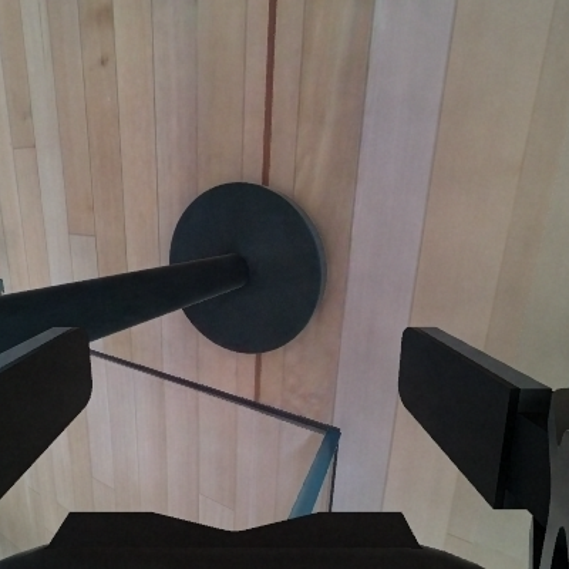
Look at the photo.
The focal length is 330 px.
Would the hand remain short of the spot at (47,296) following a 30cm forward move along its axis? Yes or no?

no

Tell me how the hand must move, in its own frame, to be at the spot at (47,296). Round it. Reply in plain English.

Measured from the fingertips in the tool frame, the spot at (47,296) lies 17cm to the left, 2cm down and 18cm forward.

